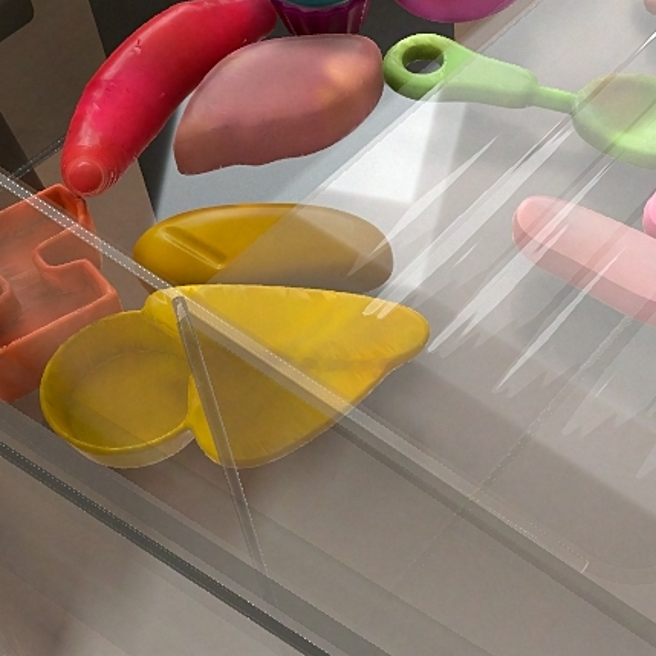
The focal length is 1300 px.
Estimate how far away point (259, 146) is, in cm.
34.5
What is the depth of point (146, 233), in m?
0.323
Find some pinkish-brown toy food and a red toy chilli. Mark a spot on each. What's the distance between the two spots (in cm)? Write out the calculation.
Pinkish-brown toy food: at (231, 120), depth ≈ 34.3 cm
Red toy chilli: at (181, 45), depth ≈ 35.4 cm
Difference in the image plane ≈ 2.7 cm
Depth difference = 35.4 - 34.3 = 1.1 cm
Total distance = √(difference in the image plane² + depth difference²) = √(2.7² + 1.1²) = 2.9 cm
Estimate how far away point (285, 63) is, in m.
0.357
